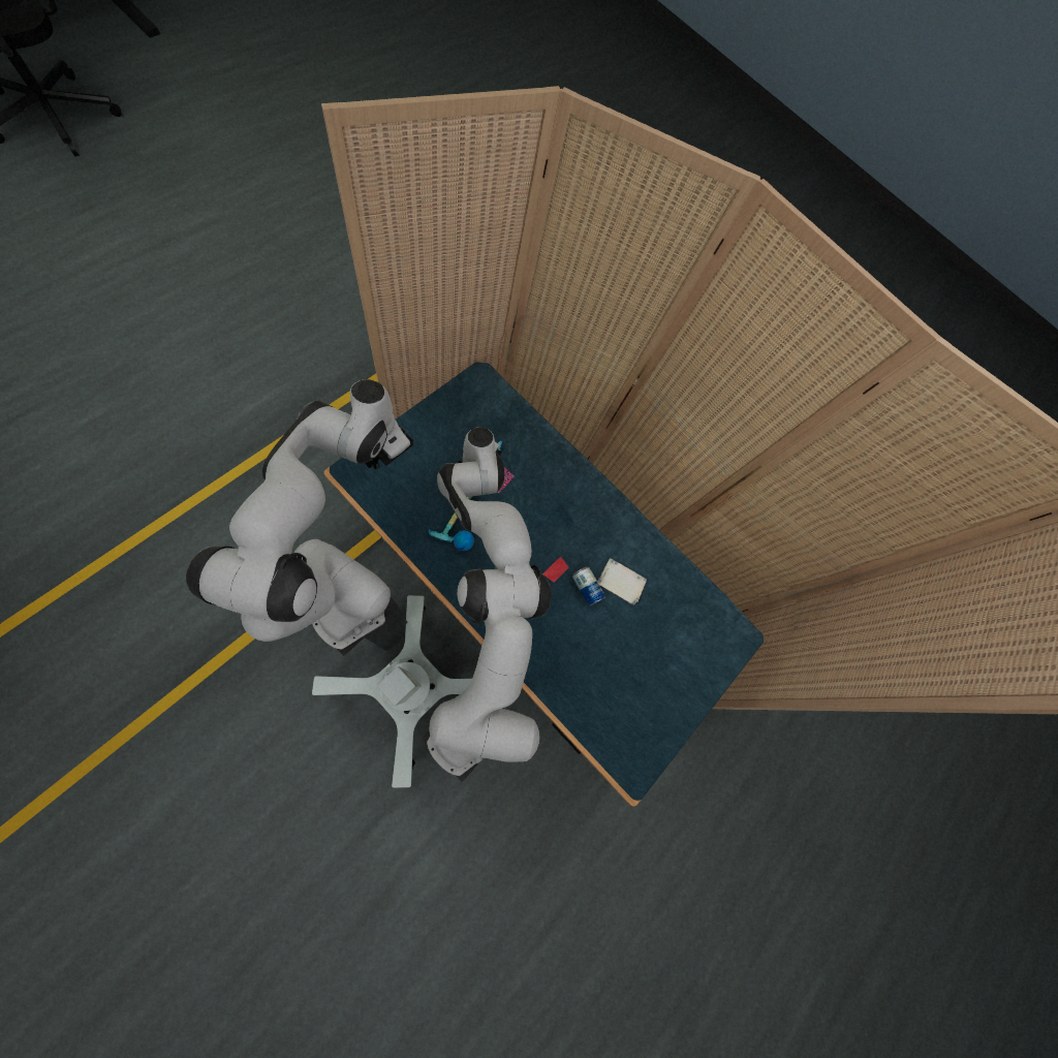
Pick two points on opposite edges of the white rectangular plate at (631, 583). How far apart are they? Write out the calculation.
Actual size ~ 15.2 cm
Edges: (602, 570), (641, 593)
Size in the image = sqrt((641 - 602)**2 + (593 - 570)**2) = 45 px
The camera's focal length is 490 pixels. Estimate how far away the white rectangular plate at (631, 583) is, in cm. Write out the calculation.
Depth = focal length * actual size / size in the image = 490 * 15.2 / 45 = 165.5 cm
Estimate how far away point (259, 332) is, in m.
2.56
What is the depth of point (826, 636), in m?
1.59
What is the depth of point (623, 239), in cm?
130.5
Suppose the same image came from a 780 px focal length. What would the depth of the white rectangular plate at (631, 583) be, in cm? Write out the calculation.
Depth = focal length * actual size / size in the image = 780 * 15.2 / 45 = 263.5 cm
